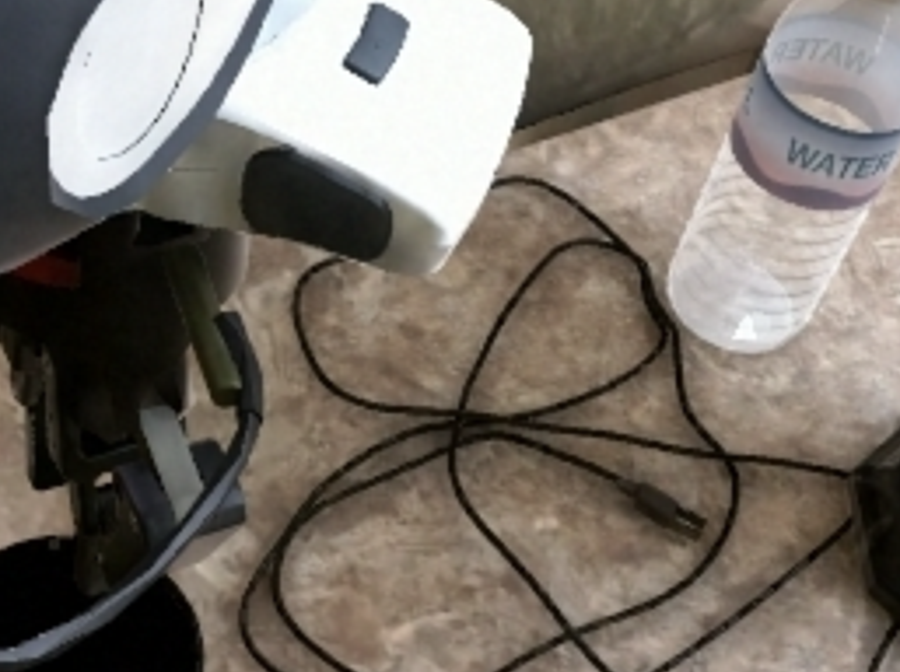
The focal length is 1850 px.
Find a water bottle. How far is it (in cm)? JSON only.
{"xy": [824, 152], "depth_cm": 67.7}
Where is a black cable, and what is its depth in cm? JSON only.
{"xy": [639, 495], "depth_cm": 71.7}
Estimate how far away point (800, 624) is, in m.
0.705
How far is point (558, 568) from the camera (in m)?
0.706
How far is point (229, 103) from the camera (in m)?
0.348
